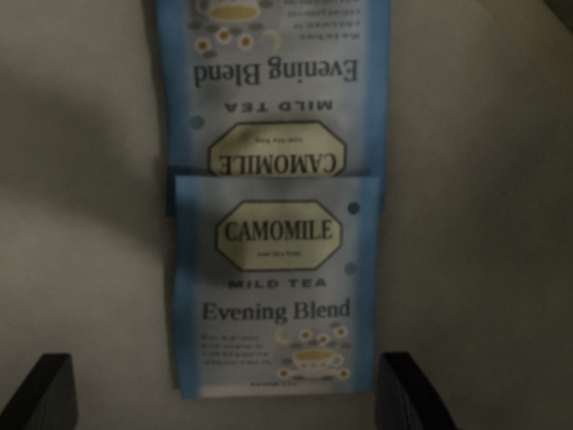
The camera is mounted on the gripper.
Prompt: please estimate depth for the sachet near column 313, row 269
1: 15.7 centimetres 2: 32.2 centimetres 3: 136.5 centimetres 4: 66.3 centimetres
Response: 1: 15.7 centimetres

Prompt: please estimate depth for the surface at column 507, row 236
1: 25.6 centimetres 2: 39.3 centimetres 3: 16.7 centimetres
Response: 3: 16.7 centimetres

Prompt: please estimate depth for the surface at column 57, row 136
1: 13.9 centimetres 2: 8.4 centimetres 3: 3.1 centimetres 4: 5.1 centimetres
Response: 1: 13.9 centimetres

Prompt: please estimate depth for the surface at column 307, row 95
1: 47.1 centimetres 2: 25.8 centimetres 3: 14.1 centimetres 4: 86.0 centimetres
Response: 3: 14.1 centimetres

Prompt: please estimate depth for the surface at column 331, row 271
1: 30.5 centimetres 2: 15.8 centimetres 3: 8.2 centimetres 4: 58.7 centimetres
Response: 2: 15.8 centimetres

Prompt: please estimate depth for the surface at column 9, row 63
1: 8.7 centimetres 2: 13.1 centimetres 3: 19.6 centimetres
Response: 2: 13.1 centimetres

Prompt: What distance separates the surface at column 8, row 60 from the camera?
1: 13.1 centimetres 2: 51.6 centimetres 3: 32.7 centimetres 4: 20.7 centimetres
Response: 1: 13.1 centimetres

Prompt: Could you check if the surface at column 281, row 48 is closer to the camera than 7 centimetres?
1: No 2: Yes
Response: 1: No

